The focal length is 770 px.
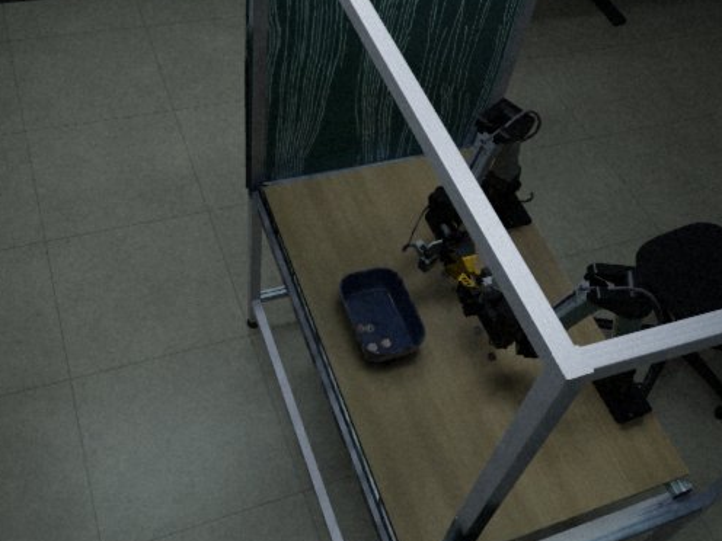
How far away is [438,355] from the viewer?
6.176 ft

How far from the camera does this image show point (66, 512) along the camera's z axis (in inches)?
90.36

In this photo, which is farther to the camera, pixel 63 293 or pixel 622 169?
pixel 622 169

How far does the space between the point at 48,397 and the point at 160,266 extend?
24.14 inches

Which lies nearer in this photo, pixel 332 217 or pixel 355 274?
pixel 355 274

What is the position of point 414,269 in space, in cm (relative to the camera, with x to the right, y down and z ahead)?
(14.0, -0.2, 203.6)

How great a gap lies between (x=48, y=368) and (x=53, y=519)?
51.3 centimetres

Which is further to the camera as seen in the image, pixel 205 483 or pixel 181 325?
pixel 181 325

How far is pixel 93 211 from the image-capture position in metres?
2.989

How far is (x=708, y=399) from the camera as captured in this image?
2.790 metres

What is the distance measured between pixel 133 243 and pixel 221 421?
2.666 feet

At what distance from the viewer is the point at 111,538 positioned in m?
2.264

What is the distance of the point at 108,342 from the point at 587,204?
6.651 feet

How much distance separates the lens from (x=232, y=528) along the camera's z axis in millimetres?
2319

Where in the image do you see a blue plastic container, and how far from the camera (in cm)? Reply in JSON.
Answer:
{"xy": [389, 311], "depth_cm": 193.8}

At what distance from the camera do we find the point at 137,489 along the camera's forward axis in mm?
2360

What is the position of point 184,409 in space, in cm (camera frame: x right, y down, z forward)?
(-57.4, 45.1, 253.5)

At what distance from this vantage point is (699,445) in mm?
2668
